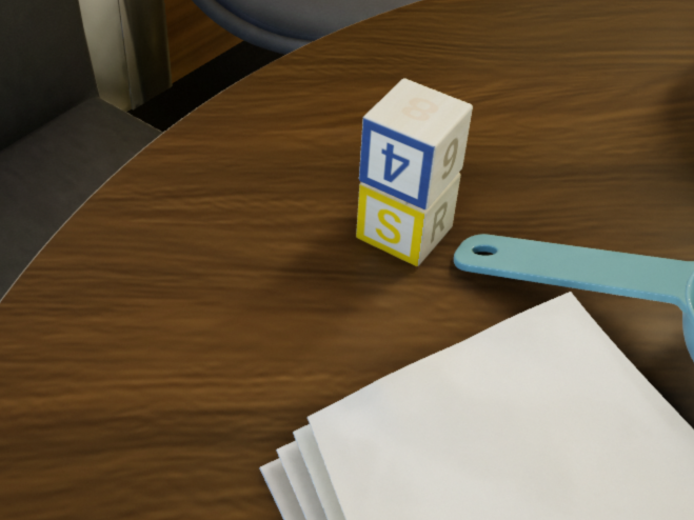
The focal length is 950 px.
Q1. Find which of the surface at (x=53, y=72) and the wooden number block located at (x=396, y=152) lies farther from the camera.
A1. the surface at (x=53, y=72)

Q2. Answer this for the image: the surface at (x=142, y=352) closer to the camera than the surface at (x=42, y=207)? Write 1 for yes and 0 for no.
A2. 1

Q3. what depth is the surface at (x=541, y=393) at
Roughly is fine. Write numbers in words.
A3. thirty-one centimetres

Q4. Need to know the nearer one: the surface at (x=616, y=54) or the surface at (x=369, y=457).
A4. the surface at (x=369, y=457)

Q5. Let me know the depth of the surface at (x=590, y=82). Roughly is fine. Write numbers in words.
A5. forty-six centimetres

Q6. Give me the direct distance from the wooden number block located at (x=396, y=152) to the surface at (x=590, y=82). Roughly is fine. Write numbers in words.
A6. seventeen centimetres

